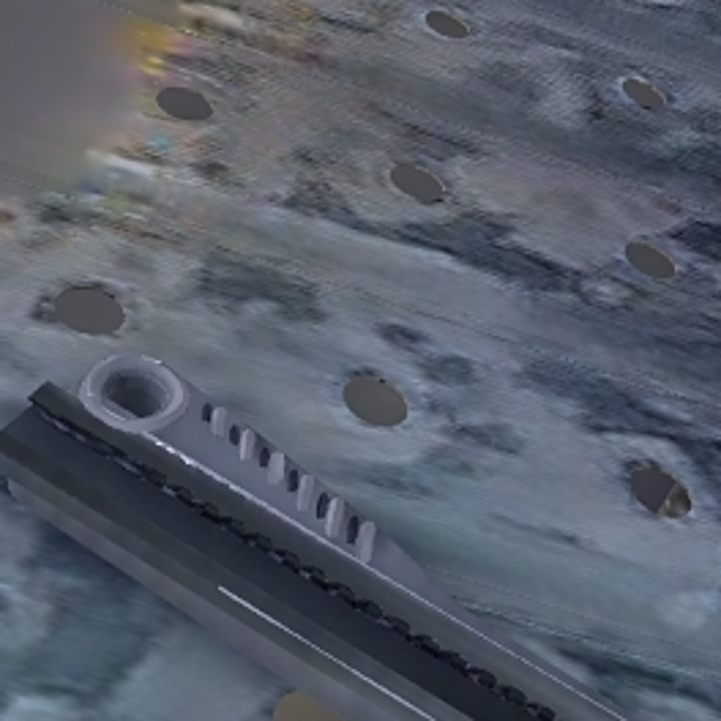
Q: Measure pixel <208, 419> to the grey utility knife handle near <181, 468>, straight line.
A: 12 mm.
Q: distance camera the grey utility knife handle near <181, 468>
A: 208 mm.
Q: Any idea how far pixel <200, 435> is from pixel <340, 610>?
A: 35 mm.
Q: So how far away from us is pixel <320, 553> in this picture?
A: 204 mm.
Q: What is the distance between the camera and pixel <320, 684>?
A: 195 mm.
